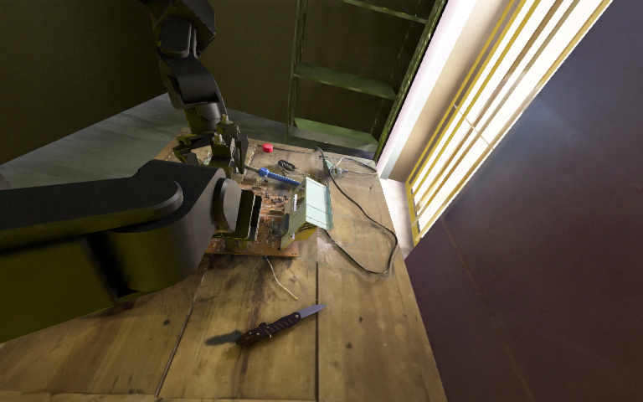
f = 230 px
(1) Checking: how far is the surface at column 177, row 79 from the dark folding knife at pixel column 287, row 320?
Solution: 16.8 inches
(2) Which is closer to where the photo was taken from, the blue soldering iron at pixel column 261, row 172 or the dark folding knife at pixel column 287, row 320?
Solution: the dark folding knife
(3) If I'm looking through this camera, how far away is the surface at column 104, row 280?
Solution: 5.6 inches
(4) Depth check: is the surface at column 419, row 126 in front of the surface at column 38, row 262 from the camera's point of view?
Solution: no
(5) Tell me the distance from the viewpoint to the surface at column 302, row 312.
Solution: 14.7 inches
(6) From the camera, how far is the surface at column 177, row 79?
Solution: 14.8 inches
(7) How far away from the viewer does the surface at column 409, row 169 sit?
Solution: 80.6 inches
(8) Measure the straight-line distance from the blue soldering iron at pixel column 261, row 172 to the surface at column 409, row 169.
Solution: 69.0 inches
